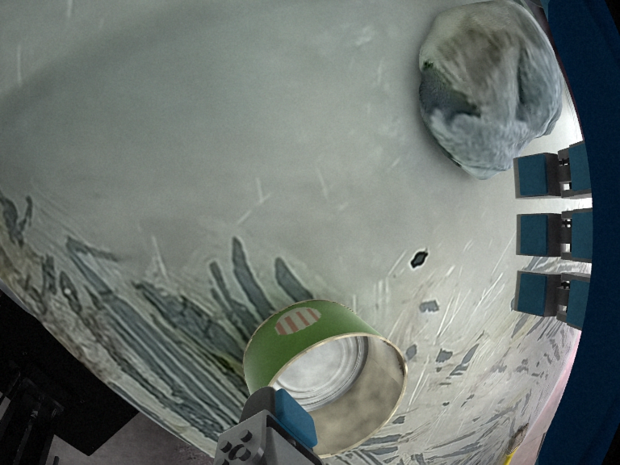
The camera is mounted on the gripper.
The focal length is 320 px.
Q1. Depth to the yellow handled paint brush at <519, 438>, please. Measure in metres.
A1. 0.465 m

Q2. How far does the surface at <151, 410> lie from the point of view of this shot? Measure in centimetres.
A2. 18.9 cm

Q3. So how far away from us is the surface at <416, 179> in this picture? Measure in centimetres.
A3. 23.4 cm

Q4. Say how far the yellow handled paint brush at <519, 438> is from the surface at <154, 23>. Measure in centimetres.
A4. 83.7 cm

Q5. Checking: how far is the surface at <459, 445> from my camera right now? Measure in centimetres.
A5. 35.4 cm

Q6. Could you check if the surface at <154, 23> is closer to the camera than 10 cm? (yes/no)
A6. no

